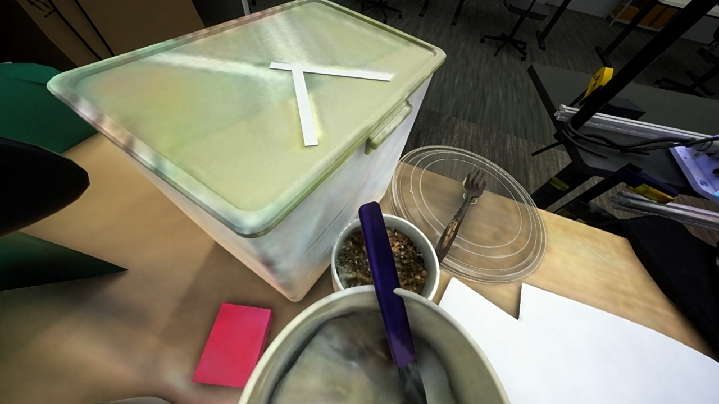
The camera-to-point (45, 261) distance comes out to 6.9in.
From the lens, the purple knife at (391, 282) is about 4.0in away.
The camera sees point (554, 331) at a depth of 7.9in.
